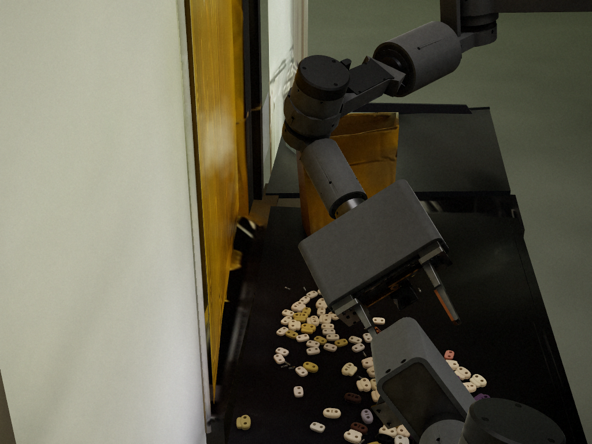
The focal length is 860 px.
- Of the spot at [490, 225] and the spot at [486, 29], which has the smaller depth?
- The spot at [486, 29].
- What's the range from the camera to the spot at [330, 286]? I need it in inches.
- 35.1 inches.
- Find the distance between the spot at [336, 228] and the camera. I need it in inches.
- 36.1 inches.
